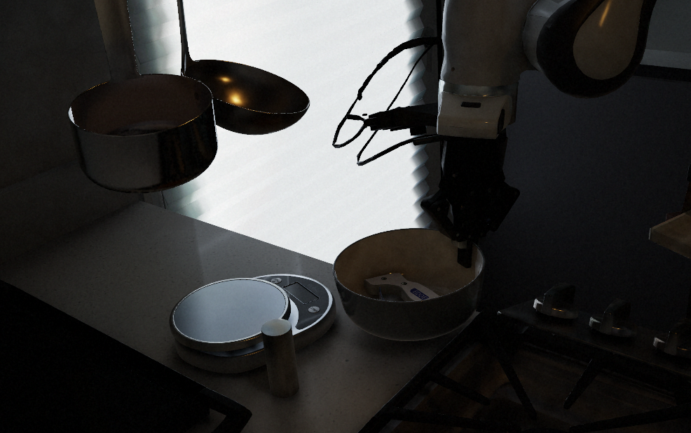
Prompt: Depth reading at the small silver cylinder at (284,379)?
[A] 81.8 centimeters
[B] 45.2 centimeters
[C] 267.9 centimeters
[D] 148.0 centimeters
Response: [A]

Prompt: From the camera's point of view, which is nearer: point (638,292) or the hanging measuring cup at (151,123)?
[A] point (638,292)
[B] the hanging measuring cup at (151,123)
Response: [B]

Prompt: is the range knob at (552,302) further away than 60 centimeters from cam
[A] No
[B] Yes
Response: [B]

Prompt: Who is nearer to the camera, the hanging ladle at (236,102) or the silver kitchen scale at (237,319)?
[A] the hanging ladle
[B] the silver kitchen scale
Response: [A]

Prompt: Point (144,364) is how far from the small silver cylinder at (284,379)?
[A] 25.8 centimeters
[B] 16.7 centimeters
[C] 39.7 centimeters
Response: [B]

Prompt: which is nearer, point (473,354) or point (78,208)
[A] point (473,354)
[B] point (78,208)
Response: [A]

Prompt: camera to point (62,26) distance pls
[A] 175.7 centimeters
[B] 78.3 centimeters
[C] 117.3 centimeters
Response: [C]

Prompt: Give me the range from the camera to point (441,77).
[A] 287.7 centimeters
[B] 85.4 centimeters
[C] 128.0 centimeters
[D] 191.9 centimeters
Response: [B]

